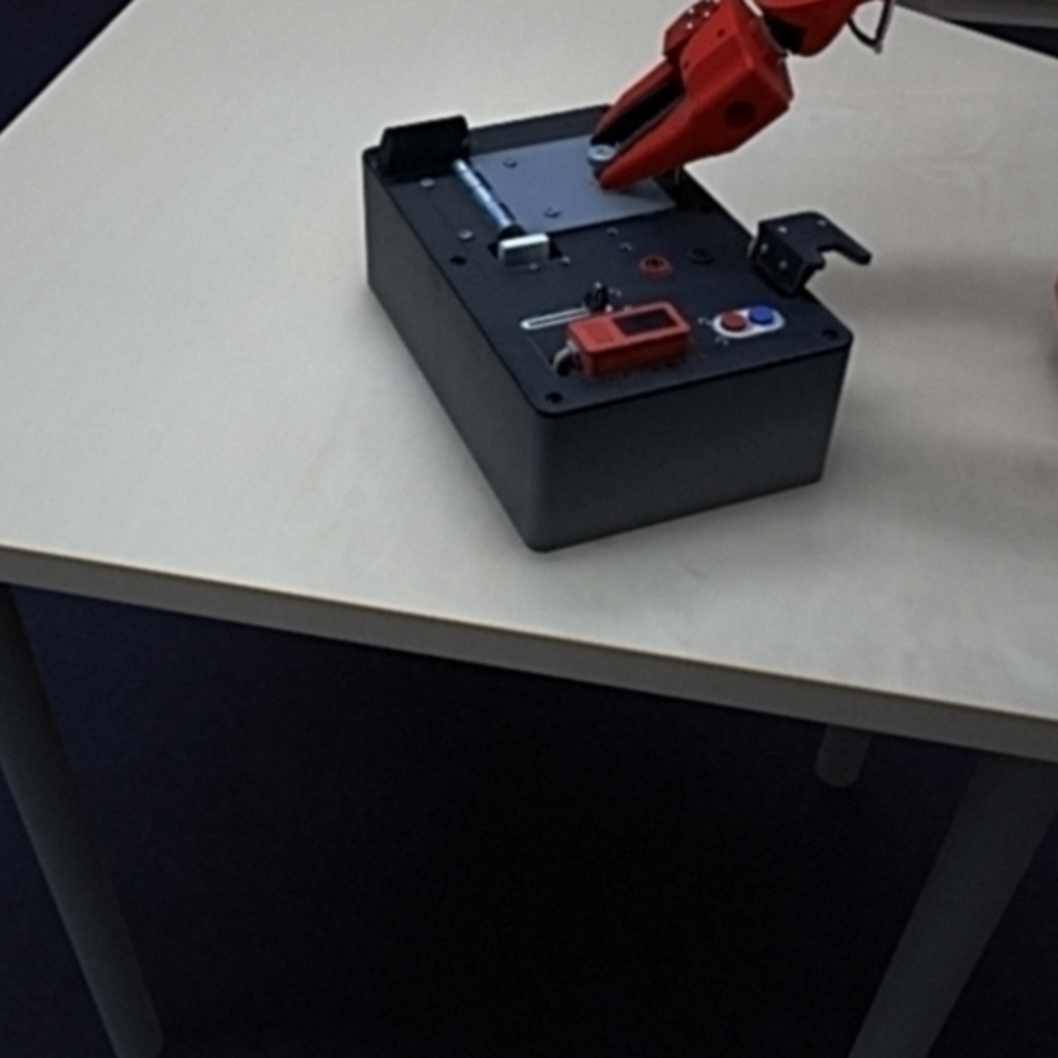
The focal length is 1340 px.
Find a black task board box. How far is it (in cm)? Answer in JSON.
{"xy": [599, 323], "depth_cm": 58.2}
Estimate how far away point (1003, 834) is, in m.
0.71
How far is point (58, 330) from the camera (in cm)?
75.4
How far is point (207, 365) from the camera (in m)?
0.73
